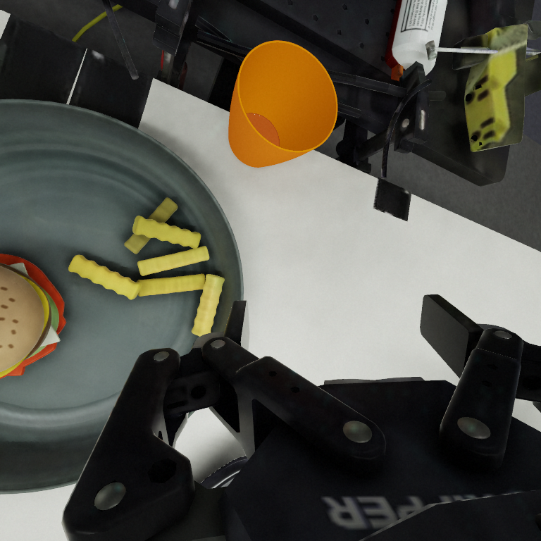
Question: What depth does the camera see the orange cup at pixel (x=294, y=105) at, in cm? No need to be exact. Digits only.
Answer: 27

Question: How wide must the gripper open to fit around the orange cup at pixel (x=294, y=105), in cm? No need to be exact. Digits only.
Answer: 8

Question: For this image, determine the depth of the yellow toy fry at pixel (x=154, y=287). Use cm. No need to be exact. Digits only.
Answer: 25

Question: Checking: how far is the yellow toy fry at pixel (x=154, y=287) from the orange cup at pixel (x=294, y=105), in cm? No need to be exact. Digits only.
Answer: 19

